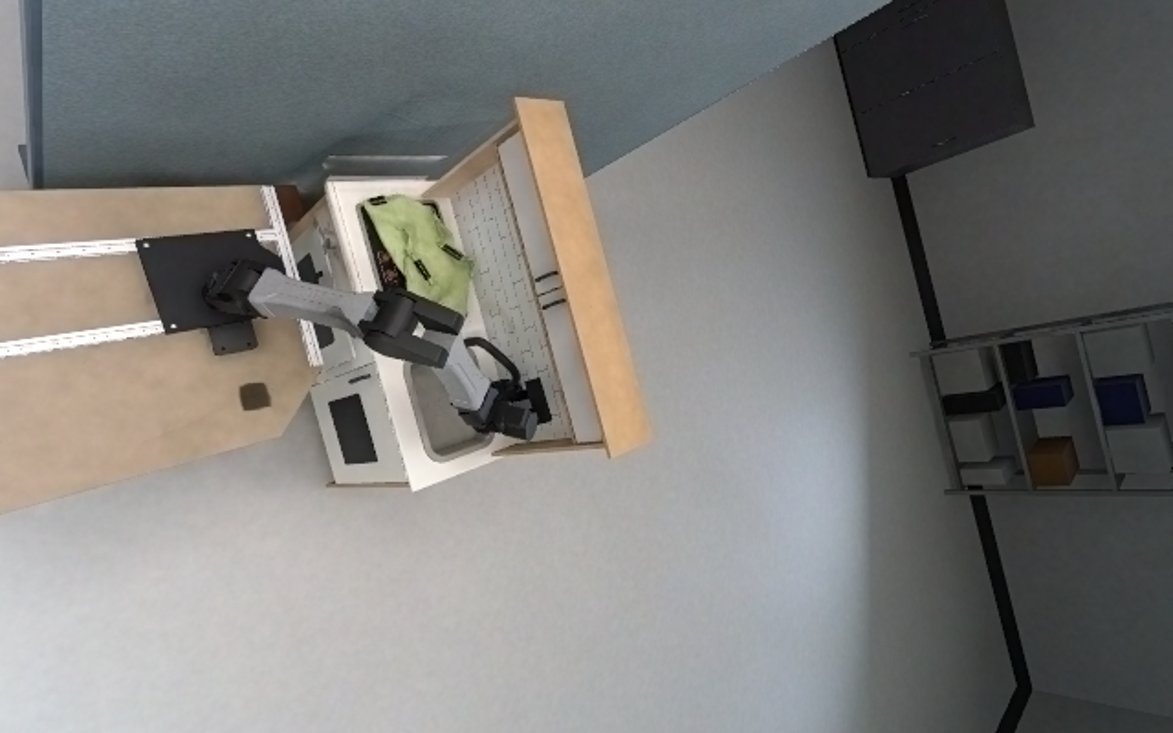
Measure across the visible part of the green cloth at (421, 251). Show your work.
True size ≈ 30.4 cm
Endpoints: (378, 196), (467, 309)
Size in the image = √((467 - 378)² + (309 - 196)²) = 144 px
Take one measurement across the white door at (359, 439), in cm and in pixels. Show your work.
True size ≈ 25.7 cm
Endpoints: (342, 375), (372, 483)
Size in the image = √((372 - 342)² + (483 - 375)²) = 112 px
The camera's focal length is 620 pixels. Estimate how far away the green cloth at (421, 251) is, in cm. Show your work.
Distance from the camera = focal length · true size / size in the image = 620 · 30.4 / 144 = 130.9 cm
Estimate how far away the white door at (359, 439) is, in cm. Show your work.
Distance from the camera = focal length · true size / size in the image = 620 · 25.7 / 112 = 142.3 cm
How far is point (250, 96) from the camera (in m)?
1.033
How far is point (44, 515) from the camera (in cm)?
130.9
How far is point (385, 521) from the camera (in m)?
1.776
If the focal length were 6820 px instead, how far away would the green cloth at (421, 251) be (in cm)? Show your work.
Distance from the camera = focal length · true size / size in the image = 6820 · 30.4 / 144 = 1439.8 cm
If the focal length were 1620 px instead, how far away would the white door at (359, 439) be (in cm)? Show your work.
Distance from the camera = focal length · true size / size in the image = 1620 · 25.7 / 112 = 371.7 cm
